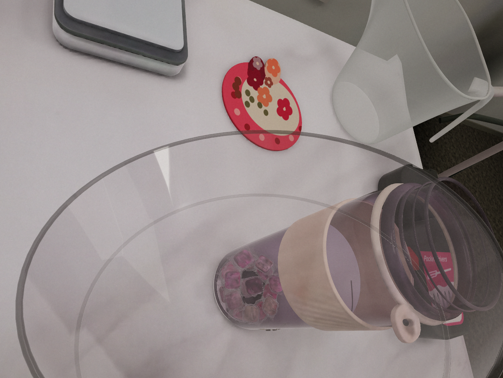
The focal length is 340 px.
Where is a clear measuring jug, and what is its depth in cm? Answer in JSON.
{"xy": [418, 48], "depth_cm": 33.8}
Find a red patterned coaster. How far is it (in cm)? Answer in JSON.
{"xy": [249, 90], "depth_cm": 40.0}
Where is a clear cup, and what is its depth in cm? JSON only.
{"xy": [127, 294], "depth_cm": 9.9}
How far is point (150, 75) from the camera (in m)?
0.339
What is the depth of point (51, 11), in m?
0.303
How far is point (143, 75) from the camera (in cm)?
33.5
